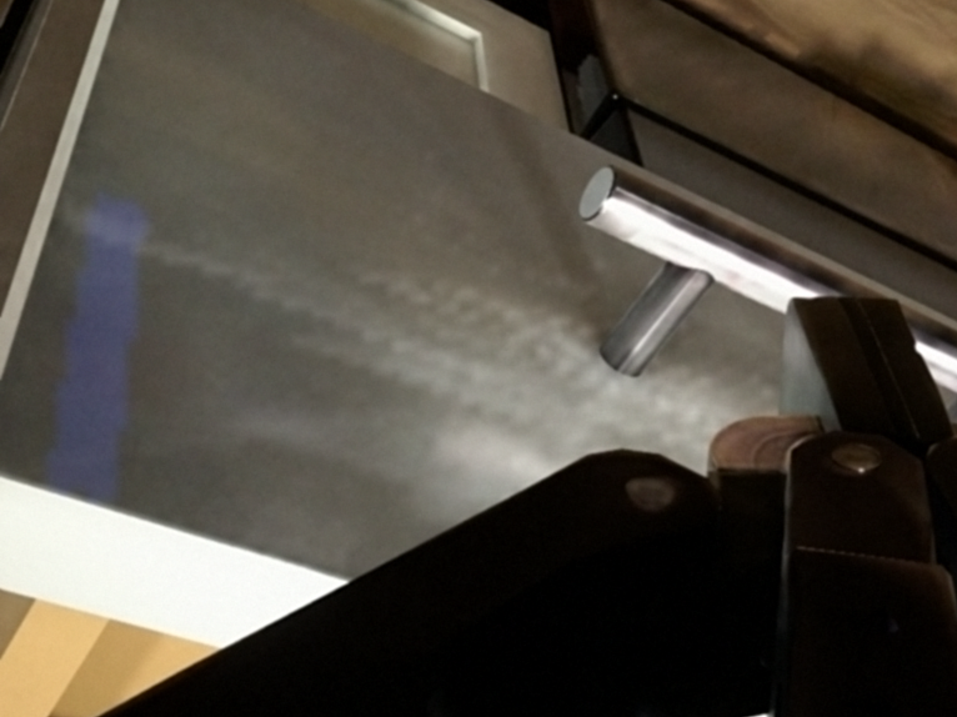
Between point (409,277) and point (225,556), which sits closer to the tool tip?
point (225,556)
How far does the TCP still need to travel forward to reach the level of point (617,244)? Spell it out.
fourteen centimetres
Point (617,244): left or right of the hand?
left
